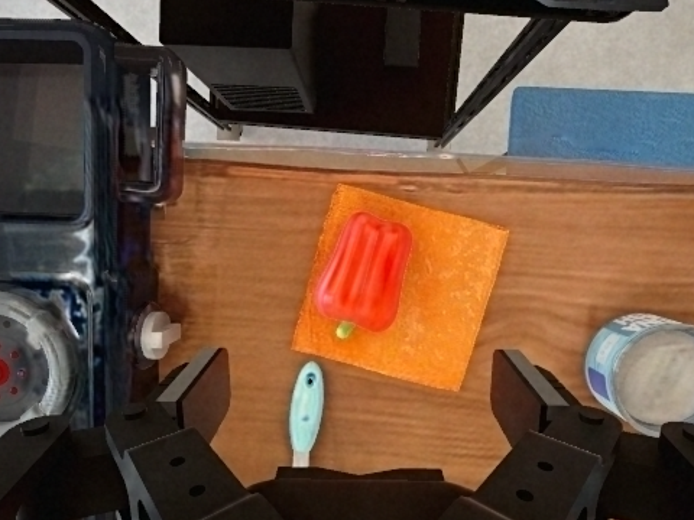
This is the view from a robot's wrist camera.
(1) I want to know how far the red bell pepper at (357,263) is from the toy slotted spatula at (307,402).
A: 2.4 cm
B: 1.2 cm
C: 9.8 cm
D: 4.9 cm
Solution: C: 9.8 cm
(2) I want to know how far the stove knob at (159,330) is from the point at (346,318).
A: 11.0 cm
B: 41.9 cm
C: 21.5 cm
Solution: A: 11.0 cm
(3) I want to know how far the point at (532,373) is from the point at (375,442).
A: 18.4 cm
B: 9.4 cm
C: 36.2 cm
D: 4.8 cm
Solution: A: 18.4 cm
